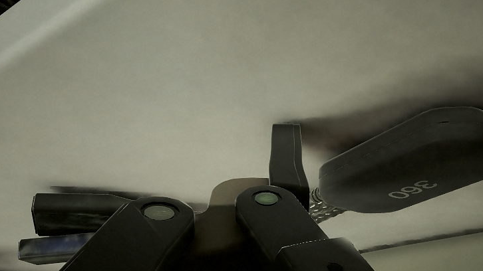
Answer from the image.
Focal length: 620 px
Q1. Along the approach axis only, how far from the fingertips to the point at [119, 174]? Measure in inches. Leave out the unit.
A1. 0.8

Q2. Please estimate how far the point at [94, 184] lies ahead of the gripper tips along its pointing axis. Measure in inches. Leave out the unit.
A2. 1.0

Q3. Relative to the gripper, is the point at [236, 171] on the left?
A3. Yes.

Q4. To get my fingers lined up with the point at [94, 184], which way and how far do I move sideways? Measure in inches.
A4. left by 3.6

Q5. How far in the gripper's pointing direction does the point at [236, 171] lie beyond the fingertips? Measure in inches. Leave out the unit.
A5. 0.6

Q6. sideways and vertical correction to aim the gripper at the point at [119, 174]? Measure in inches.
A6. left by 3.1 / down by 0.5

